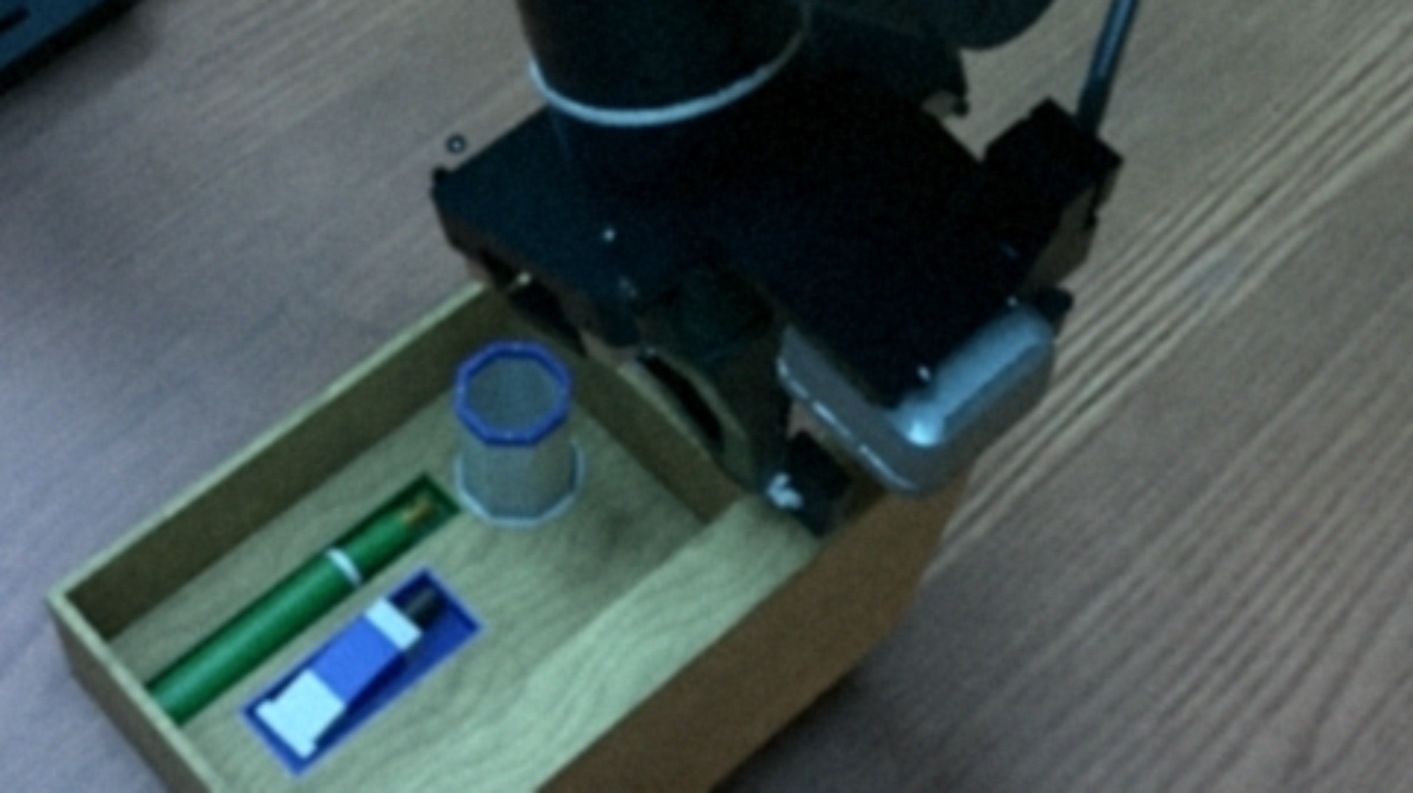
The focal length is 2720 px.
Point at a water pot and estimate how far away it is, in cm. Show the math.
Position in the image: (524, 386)
Endpoints: (459, 431), (569, 431)
Apparent size = 569 − 459 = 110 px
Real size ≈ 3.4 cm
Depth = focal length × real size ÷ apparent size = 2720 × 3.4 ÷ 110 = 84.1 cm
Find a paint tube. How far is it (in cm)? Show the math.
Position in the image: (365, 653)
Endpoints: (280, 736), (437, 594)
Apparent size = √((437 − 280)² + (736 − 594)²) = 212 px
Real size ≈ 6.4 cm
Depth = focal length × real size ÷ apparent size = 2720 × 6.4 ÷ 212 = 82.1 cm
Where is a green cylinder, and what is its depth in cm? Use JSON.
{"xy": [304, 600], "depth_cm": 83.4}
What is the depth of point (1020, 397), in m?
0.521
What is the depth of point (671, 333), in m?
0.550
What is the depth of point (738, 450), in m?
0.603
